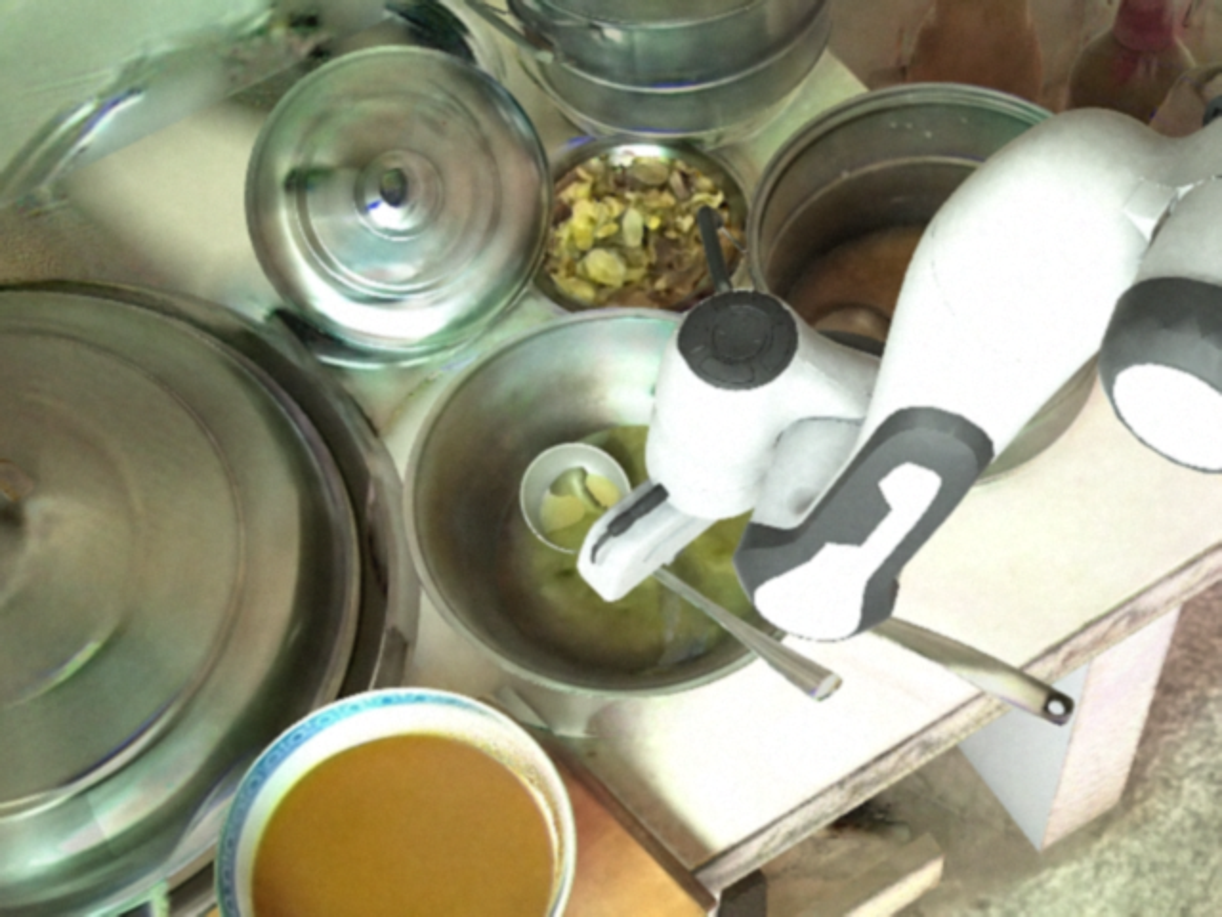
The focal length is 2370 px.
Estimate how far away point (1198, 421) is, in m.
1.047
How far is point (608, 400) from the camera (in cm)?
189.0
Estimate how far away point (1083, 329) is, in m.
1.168
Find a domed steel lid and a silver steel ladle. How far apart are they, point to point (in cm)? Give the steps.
Domed steel lid: pixel (440, 213), depth ~ 193.1 cm
Silver steel ladle: pixel (606, 484), depth ~ 186.1 cm
Gap across the image ~ 25.8 cm
Depth gap = 193.1 - 186.1 = 7.0 cm
Distance = sqrt(gap across the image**2 + depth gap**2) = sqrt(25.8**2 + 7.0**2) = 26.7 cm
